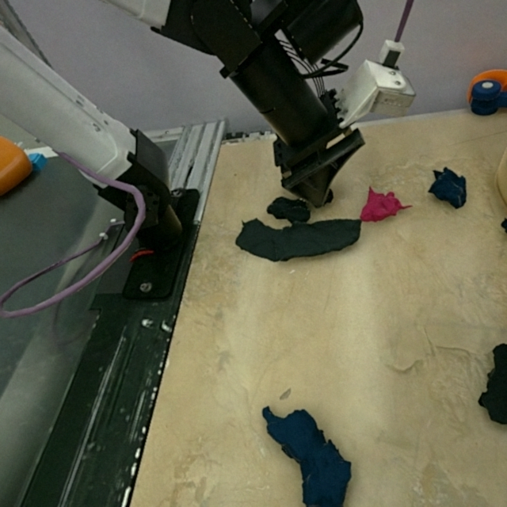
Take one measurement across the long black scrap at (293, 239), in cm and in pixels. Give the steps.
Physical size ≈ 15.9 cm
Endpoints: (235, 239), (357, 240)
Apparent size = sqrt((357 - 235)^2 + (240 - 239)^2) = 122 px
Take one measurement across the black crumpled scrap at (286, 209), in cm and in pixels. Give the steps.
Physical size ≈ 6.4 cm
Endpoints: (266, 207), (310, 213)
Apparent size = sqrt((310 - 266)^2 + (213 - 207)^2) = 44 px
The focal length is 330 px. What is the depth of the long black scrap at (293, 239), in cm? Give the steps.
Depth = focal length * physical size / apparent size = 330 * 15.9 / 122 = 43.0 cm
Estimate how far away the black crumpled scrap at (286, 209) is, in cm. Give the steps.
Depth = focal length * physical size / apparent size = 330 * 6.4 / 44 = 48.0 cm
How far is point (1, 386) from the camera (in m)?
0.40
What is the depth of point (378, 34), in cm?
50.6
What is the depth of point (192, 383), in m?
0.36
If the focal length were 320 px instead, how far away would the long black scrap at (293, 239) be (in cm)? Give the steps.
Depth = focal length * physical size / apparent size = 320 * 15.9 / 122 = 41.7 cm
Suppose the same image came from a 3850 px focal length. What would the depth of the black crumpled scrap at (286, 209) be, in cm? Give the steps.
Depth = focal length * physical size / apparent size = 3850 * 6.4 / 44 = 560.0 cm
